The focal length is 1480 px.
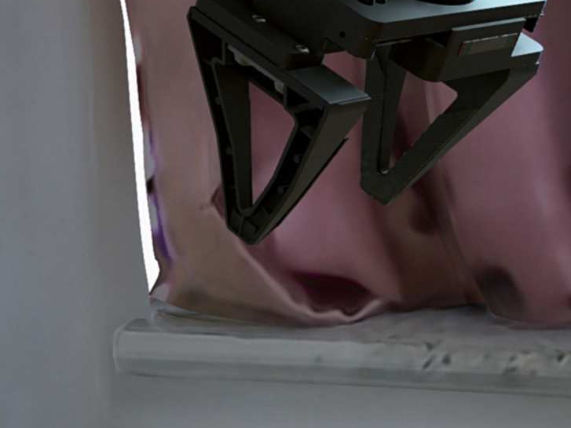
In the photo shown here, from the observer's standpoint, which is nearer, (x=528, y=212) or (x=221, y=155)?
(x=221, y=155)

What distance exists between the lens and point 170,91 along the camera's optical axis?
1.278 meters

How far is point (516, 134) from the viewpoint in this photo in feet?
4.023

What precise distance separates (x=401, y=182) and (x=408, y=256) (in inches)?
31.55

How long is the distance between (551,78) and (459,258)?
0.726 feet

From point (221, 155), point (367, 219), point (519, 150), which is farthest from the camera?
point (367, 219)

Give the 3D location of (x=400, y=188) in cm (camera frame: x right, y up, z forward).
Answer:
(4.4, 1.0, 56.6)

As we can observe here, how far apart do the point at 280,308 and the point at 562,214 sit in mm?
265

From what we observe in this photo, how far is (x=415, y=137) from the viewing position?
130.9 centimetres

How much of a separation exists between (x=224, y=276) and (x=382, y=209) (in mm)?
156

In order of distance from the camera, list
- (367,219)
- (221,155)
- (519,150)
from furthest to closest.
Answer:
1. (367,219)
2. (519,150)
3. (221,155)

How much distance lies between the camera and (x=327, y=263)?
4.340ft

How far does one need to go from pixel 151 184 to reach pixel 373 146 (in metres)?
0.772

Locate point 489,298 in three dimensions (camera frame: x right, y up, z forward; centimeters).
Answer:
(18.6, -7.7, 134.9)

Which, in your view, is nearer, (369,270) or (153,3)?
(153,3)

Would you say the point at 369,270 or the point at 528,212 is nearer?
the point at 528,212

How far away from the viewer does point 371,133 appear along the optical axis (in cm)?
57.2

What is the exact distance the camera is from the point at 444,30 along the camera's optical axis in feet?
1.584

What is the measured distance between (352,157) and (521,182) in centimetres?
15.2

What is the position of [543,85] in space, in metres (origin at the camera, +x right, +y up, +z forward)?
(0.212, 0.105, 1.216)

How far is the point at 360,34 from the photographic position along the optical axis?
456mm

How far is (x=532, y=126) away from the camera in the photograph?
1221 mm

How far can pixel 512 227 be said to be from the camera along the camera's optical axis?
1.277 meters
